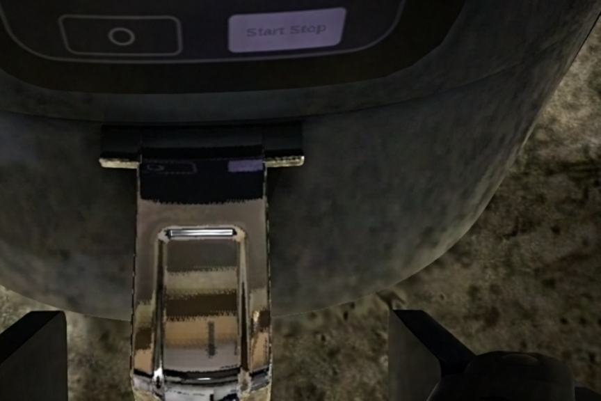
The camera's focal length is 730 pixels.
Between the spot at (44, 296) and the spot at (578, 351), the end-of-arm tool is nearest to the spot at (44, 296).
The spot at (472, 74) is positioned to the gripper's right.
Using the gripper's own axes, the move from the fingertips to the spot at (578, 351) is 149 mm right, 44 mm down and 181 mm forward.
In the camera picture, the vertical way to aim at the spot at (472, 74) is up.
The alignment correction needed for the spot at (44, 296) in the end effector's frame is 73 mm left and 13 mm down.
